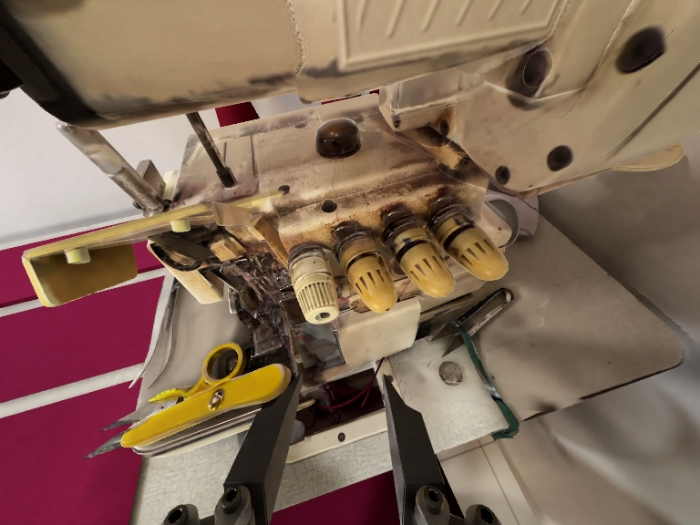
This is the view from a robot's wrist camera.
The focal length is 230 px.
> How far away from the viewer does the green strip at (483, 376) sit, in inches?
roughly 8.6 inches
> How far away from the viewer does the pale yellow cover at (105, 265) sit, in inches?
roughly 3.3 inches
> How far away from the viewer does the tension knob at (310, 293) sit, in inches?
roughly 3.9 inches
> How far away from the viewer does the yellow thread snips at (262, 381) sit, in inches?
roughly 5.5 inches
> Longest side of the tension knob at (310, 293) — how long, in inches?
roughly 1.3 inches
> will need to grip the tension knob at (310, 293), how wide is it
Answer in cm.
roughly 1.8 centimetres
